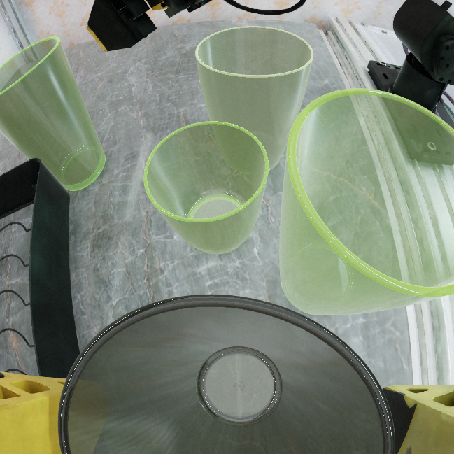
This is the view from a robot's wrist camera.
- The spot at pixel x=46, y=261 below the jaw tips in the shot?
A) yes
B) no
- B
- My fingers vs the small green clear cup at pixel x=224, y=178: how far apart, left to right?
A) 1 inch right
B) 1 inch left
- B
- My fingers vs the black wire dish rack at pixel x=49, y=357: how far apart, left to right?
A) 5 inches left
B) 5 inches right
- A
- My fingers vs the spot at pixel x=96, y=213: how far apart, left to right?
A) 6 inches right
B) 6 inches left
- B
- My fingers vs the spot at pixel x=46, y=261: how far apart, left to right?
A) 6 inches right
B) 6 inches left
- B
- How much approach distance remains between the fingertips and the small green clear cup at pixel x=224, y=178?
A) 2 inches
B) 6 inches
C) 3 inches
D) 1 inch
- B
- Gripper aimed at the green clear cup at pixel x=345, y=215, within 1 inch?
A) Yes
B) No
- B
